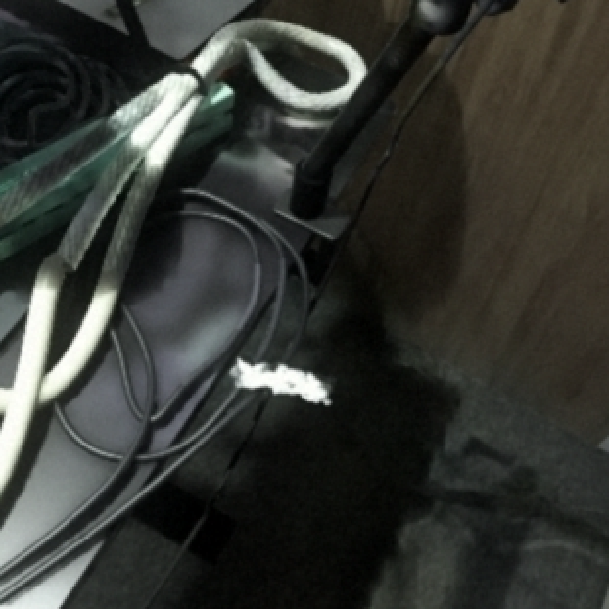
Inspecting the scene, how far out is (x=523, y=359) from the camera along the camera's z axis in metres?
1.414

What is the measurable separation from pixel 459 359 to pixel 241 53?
101.1 cm

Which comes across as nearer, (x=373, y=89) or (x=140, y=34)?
(x=373, y=89)

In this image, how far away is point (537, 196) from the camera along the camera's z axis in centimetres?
113.2

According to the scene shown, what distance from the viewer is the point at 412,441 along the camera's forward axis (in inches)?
56.72

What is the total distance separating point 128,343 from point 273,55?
320 mm

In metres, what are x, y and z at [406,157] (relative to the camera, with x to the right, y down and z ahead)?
(0.154, -0.226, 1.204)

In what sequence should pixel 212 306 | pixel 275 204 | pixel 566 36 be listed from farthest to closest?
pixel 566 36 → pixel 275 204 → pixel 212 306

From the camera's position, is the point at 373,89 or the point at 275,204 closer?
the point at 373,89

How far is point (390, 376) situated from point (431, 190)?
41.9 centimetres

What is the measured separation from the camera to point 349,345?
1529mm

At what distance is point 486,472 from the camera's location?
1.429 metres

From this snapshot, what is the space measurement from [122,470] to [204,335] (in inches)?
4.40

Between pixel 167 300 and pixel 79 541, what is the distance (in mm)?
173

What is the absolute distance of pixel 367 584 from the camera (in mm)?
1297

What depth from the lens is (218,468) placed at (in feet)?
4.473

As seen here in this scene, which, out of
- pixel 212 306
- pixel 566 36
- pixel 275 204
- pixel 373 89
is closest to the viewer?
pixel 373 89

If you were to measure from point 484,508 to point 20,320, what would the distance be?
1067mm

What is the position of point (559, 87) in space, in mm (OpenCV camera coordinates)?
(316, -272, 987)

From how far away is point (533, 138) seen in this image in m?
1.062

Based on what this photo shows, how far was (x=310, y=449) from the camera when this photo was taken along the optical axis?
1406 mm

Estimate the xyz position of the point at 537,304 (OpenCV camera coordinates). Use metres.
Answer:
(0.374, -0.002, 1.294)

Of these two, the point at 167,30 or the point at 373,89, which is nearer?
the point at 373,89
